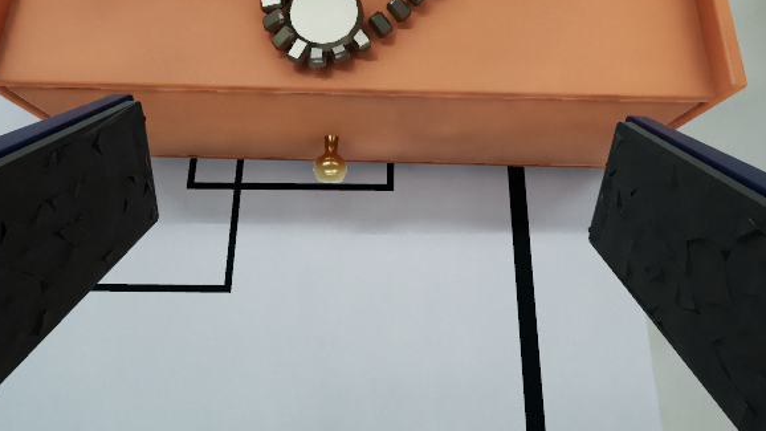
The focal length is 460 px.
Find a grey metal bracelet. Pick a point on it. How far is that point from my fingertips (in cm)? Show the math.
Where the fingertips would meet: at (373, 173), depth ~ 9.0 cm
Grey metal bracelet: at (335, 20), depth ~ 14.8 cm
Ahead = object depth - fingertip depth = 14.8 - 9.0 = 5.8 cm
Right of the fingertips ~ -1.1 cm
Down from the fingertips ~ -4.9 cm
Straight-line distance = sqrt(ahead**2 + right**2 + down**2) = sqrt(5.8**2 + (-1.1)**2 + (-4.9)**2) = 7.7 cm
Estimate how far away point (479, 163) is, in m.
0.219
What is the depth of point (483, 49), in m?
0.154
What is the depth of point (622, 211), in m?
0.080
